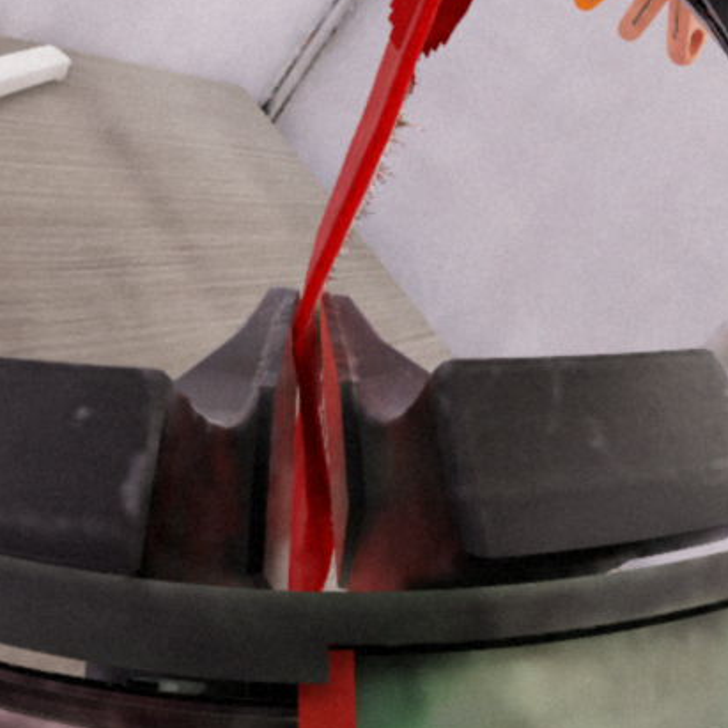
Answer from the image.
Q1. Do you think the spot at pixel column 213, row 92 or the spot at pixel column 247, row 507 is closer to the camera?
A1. spot at pixel column 247, row 507

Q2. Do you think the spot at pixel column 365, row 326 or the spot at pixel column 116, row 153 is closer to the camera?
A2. spot at pixel column 365, row 326

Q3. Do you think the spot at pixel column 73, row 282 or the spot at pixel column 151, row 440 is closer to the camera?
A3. spot at pixel column 151, row 440

